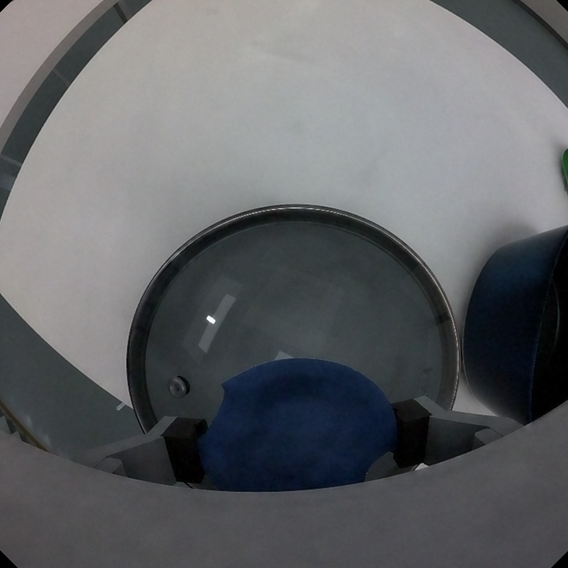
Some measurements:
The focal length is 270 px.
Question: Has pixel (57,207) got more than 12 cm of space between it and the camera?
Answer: Yes

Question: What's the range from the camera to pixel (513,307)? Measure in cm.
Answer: Depth: 12.4 cm.

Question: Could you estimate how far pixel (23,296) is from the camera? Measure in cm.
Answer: I'd estimate 18.2 cm.

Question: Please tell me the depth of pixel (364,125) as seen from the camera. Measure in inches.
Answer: Roughly 7.3 in.

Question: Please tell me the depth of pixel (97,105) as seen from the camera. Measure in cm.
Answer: 18.3 cm from the camera.

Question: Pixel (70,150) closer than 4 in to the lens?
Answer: No

